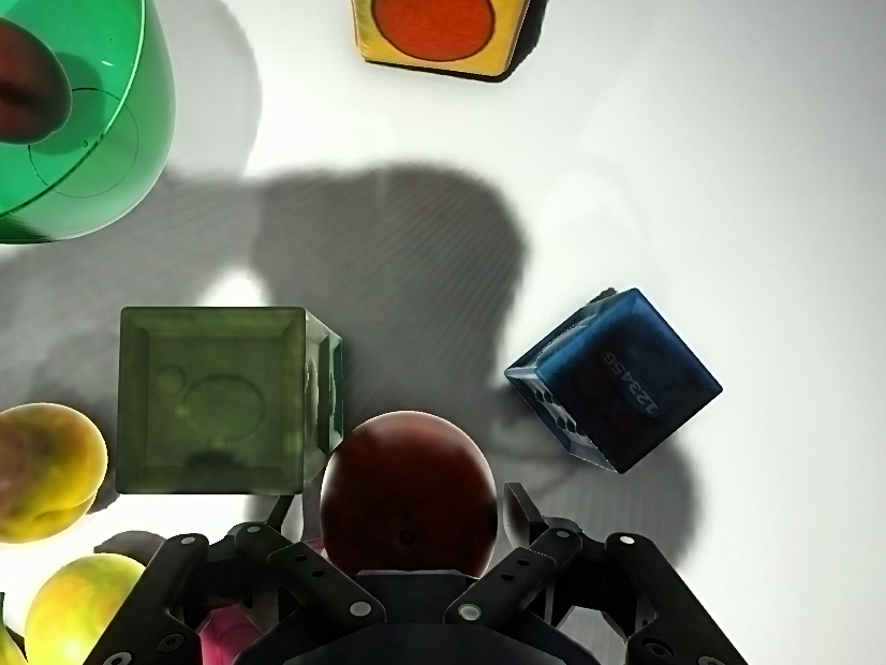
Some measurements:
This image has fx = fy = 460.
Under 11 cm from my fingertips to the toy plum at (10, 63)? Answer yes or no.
No

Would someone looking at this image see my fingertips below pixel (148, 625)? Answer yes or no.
No

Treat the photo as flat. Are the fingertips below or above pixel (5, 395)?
Below

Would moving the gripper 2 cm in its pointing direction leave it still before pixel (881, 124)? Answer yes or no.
Yes

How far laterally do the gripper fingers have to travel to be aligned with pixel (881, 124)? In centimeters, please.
Right by 25.2 cm

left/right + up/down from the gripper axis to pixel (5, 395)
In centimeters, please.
Left by 20.6 cm, up by 3.6 cm

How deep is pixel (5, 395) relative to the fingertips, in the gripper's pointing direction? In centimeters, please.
3.7 cm

